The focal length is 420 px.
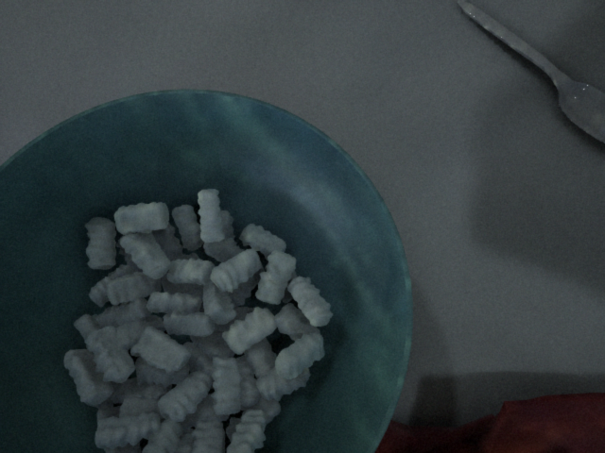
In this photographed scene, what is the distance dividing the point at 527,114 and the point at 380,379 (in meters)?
0.19

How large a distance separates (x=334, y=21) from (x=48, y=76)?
18.8cm

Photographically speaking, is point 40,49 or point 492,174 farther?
point 40,49

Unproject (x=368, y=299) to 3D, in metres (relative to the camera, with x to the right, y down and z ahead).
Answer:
(0.028, 0.032, 0.180)

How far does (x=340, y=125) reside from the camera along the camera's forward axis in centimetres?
25.0

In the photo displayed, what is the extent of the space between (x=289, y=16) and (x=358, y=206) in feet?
0.58

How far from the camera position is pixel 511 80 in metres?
0.26

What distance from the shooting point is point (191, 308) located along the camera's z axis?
0.624 ft

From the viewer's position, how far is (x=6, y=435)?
0.15 meters

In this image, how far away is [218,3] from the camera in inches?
11.35

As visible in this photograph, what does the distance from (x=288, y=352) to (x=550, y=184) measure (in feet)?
0.58

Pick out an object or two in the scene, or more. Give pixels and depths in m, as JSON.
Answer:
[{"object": "spoon", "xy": [590, 101], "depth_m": 0.252}]

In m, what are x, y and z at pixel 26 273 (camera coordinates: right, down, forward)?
(-0.121, 0.021, 0.184)

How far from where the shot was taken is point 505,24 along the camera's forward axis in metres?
0.28

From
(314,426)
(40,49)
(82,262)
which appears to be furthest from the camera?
(40,49)

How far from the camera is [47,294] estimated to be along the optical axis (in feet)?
0.63

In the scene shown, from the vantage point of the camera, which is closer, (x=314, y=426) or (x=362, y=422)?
(x=362, y=422)

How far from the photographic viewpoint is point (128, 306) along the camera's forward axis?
193 millimetres
